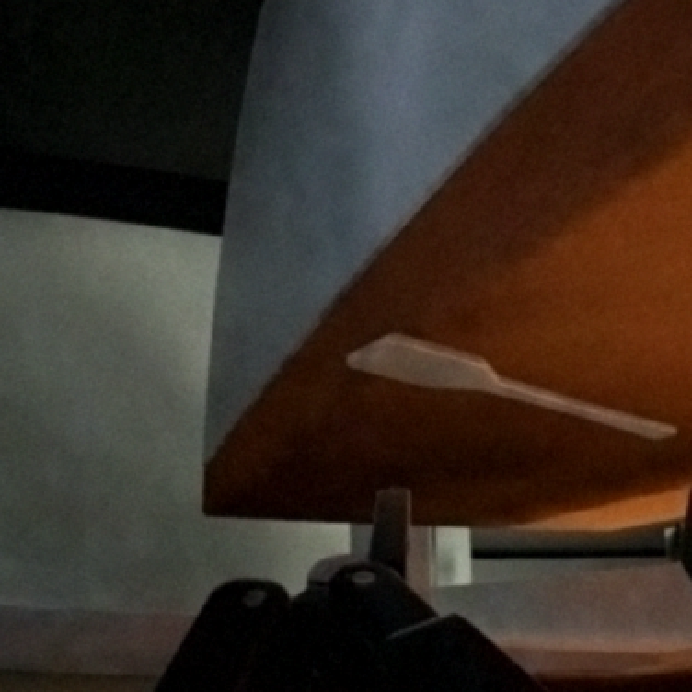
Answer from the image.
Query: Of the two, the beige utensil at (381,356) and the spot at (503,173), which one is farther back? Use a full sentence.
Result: From the camera's viewpoint, the farther of the beige utensil at (381,356) and the spot at (503,173) is the beige utensil at (381,356).
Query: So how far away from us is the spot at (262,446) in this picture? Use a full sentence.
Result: The spot at (262,446) sits 326mm from the camera.
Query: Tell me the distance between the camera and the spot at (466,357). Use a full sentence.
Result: Looking through the camera, the spot at (466,357) is about 182mm away.
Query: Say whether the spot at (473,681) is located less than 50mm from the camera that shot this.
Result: no
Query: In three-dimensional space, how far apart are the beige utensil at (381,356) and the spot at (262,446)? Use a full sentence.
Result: The estimated distance from the spot at (262,446) to the beige utensil at (381,356) is 161mm.
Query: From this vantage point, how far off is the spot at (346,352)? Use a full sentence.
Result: From the look of it, the spot at (346,352) is 223mm from the camera.
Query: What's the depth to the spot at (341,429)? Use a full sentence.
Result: From the viewpoint of this photo, the spot at (341,429) is 262mm away.
